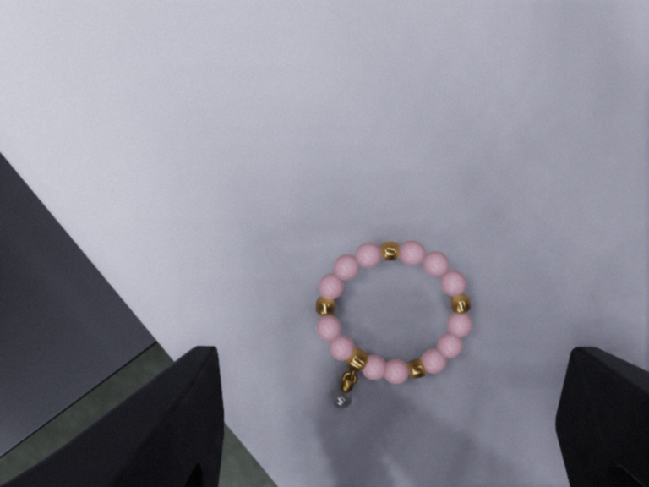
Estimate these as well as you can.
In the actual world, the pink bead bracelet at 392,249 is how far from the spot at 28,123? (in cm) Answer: Approx. 6.3 cm.
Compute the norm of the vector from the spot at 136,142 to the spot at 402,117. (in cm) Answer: Approx. 4.4 cm.
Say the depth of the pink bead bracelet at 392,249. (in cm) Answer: Approx. 10.1 cm.
